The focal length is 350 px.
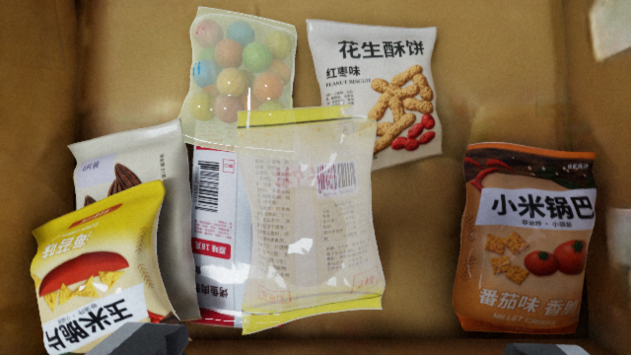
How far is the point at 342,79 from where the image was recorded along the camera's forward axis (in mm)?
205

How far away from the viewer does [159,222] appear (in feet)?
0.666

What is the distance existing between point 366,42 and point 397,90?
3.6 cm

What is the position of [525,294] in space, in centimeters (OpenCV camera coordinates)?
(11.8, 6.5, 19.3)

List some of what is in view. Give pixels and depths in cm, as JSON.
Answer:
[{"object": "orange snack bag", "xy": [534, 197], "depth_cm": 18.9}, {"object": "white cookie packet", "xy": [343, 69], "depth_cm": 20.6}, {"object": "yellow edged snack bag", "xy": [280, 172], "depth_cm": 18.9}]

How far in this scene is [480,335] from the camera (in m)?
0.217

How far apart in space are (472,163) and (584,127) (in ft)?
0.236

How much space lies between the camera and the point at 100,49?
243 mm

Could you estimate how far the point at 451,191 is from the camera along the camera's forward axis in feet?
0.730

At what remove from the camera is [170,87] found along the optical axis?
23.8cm

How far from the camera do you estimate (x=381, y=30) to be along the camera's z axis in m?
0.216

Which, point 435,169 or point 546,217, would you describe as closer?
point 546,217

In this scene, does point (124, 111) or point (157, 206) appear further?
point (124, 111)

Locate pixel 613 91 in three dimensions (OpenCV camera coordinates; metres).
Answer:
(0.163, -0.047, 0.189)

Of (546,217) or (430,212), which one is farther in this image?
(430,212)

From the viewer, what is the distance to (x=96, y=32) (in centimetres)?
24.4

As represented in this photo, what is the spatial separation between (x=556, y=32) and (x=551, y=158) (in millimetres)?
89
